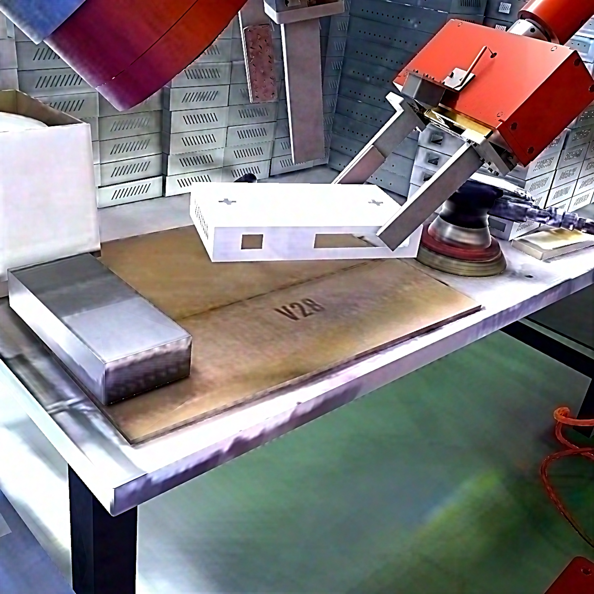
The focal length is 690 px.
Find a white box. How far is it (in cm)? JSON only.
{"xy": [277, 209], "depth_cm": 52.4}
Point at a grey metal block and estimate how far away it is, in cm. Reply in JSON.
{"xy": [152, 347], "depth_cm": 51.2}
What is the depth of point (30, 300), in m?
0.565
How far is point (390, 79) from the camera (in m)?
0.980
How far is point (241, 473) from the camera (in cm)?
127.6
